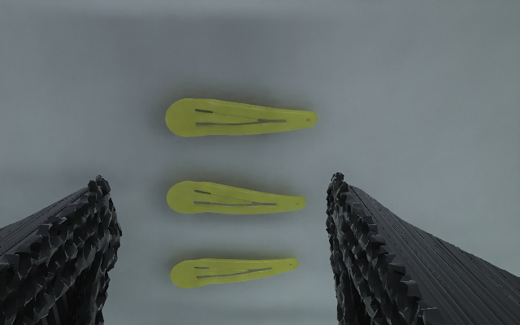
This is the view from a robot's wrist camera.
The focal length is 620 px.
the yellow hair clip @ (237, 112) forward separation from the fingertips along the gripper's pointing direction = 45 millimeters.
the point at (350, 104) forward distance from tips along the gripper's pointing direction = 49 millimeters.
the point at (47, 49) vs the point at (503, 234) closer to fingers = The point at (47, 49).
the yellow hair clip @ (237, 112) left-right offset from the fingertips = Right by 2 millimeters.
